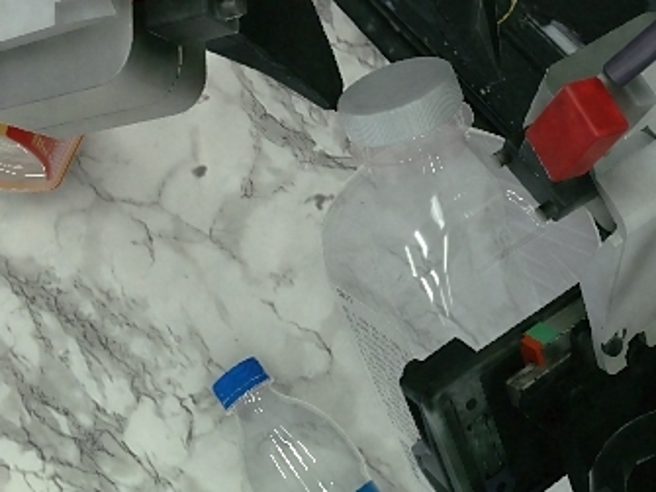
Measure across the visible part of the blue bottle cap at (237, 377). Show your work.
Actual size ≈ 3.0 cm
Edge pixels: (215, 395), (258, 362)
Size in the image = √((258 − 215)² + (395 − 362)²) = 54 px
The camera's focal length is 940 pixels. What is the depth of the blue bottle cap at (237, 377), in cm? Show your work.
Depth = focal length × actual size ÷ size in the image = 940 × 3.0 ÷ 54 = 52.2 cm
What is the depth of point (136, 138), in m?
0.610
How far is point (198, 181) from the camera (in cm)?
59.8
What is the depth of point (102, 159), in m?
0.607
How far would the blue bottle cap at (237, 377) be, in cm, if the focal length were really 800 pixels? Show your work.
Depth = focal length × actual size ÷ size in the image = 800 × 3.0 ÷ 54 = 44.4 cm
